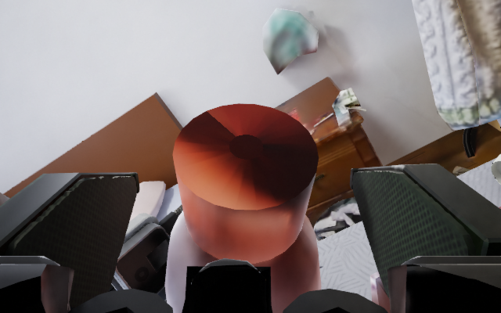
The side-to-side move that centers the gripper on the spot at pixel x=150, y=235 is 0.068 m left.
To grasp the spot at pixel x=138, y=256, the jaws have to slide left.
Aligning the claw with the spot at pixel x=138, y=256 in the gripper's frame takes 0.074 m left and 0.104 m down.
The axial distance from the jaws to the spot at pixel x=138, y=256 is 0.112 m.
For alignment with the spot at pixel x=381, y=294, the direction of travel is right.
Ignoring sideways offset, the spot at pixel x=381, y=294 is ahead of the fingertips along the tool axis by 0.064 m.
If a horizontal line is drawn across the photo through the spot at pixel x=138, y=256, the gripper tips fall above it.
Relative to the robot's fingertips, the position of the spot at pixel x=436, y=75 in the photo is higher.
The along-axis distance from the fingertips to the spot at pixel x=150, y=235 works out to 0.121 m.
